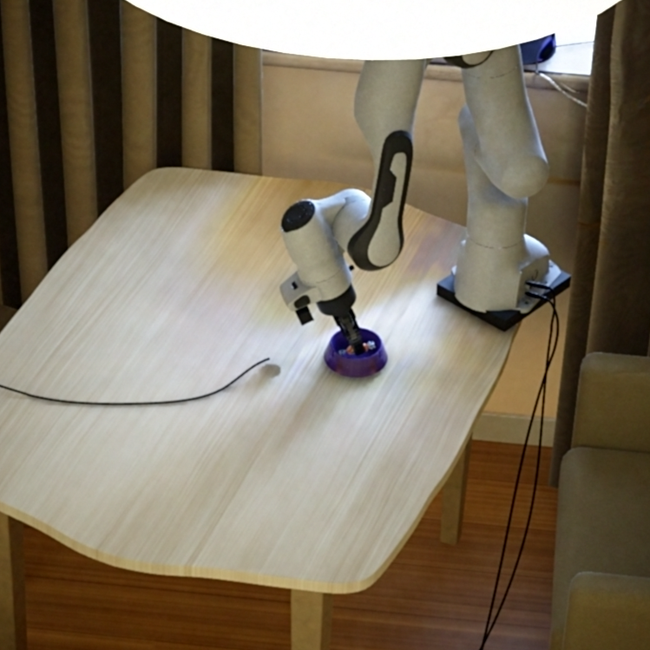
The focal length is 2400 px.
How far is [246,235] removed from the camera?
4782 mm

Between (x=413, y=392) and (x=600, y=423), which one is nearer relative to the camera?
(x=413, y=392)

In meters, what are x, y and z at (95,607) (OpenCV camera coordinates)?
(-0.477, 0.589, 4.984)

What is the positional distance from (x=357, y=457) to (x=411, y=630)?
0.818 m

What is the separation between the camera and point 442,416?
14.266 feet

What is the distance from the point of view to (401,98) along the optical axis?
4.143 meters

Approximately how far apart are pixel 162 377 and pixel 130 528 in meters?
0.414

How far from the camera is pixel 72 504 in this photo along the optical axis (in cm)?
413.4

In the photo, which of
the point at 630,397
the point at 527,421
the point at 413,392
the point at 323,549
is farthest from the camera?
the point at 527,421

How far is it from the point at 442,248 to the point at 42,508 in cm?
107.2

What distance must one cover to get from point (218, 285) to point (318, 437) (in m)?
0.493

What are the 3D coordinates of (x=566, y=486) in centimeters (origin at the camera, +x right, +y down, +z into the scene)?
(47.4, 31.7, 470.5)

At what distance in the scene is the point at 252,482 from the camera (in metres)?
4.191

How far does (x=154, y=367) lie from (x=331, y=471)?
1.417 ft

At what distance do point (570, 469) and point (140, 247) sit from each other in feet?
3.141

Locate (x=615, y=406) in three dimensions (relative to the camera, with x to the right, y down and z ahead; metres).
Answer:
(0.575, 0.161, 4.740)

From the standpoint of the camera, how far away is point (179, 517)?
4.115 meters

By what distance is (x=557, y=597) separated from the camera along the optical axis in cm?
446.3

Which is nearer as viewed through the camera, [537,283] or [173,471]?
[173,471]

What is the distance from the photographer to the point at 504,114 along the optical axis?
4.296 meters

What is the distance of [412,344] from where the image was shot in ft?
14.818

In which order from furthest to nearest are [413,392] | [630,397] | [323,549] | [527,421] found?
[527,421], [630,397], [413,392], [323,549]
